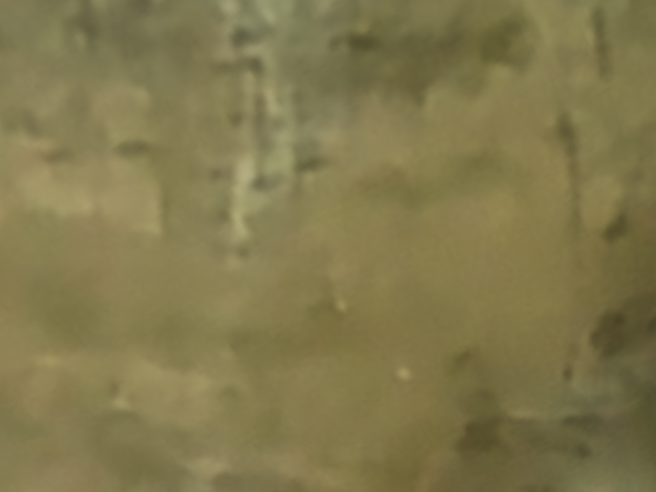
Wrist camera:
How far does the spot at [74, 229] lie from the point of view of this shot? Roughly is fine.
5 cm.
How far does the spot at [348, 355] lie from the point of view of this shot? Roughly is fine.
5 cm.
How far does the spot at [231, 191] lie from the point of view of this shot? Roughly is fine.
5 cm.
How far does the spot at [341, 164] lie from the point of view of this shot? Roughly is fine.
5 cm.
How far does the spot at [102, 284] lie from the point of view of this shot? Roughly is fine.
5 cm.
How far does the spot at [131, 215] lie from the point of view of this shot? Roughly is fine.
5 cm.
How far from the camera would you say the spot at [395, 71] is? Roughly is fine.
5 cm.
